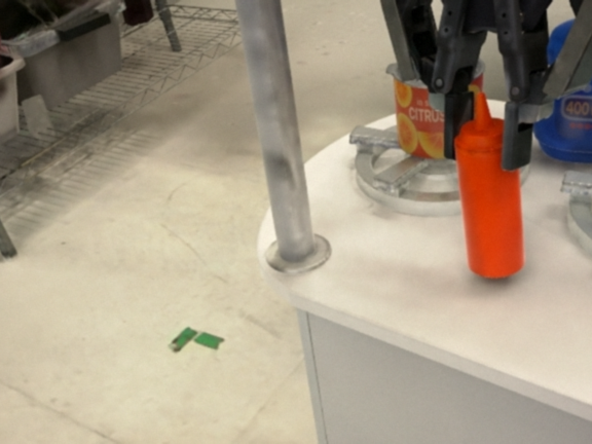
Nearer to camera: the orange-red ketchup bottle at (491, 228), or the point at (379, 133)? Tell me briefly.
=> The orange-red ketchup bottle at (491, 228) is closest.
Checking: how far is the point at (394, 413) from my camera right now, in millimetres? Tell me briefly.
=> About 517 millimeters from the camera.
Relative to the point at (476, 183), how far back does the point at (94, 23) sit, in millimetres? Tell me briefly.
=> Looks like 1120 millimeters.
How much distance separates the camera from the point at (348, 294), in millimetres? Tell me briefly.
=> 494 millimeters.
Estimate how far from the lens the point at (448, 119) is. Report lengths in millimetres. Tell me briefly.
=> Roughly 445 millimeters.
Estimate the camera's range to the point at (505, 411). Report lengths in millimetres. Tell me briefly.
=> About 450 millimeters.
